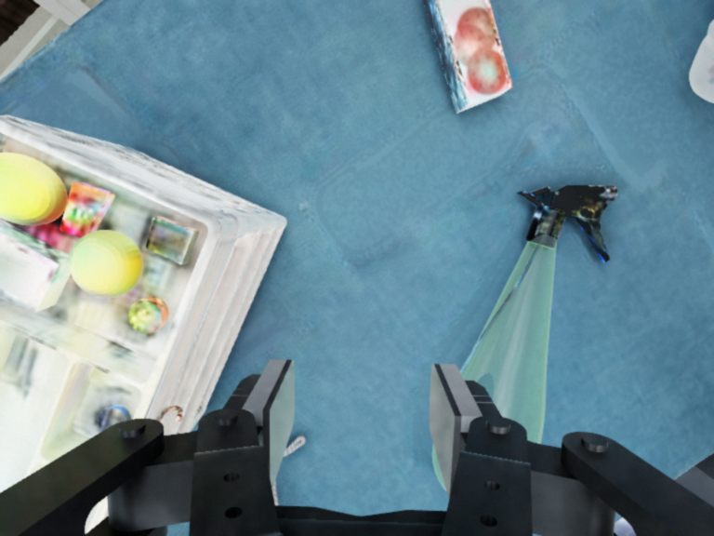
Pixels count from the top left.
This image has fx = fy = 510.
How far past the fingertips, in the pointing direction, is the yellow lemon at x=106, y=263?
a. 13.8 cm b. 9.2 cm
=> b
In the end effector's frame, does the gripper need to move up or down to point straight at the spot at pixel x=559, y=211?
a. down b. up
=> b
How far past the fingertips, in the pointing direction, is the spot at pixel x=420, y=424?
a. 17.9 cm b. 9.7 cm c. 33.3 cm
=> c
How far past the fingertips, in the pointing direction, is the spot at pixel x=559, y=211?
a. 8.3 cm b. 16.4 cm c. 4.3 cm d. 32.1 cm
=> d
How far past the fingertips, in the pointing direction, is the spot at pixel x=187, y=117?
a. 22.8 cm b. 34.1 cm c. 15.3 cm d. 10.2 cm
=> b
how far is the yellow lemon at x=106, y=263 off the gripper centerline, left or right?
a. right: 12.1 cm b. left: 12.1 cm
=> b
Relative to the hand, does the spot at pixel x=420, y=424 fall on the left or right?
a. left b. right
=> b
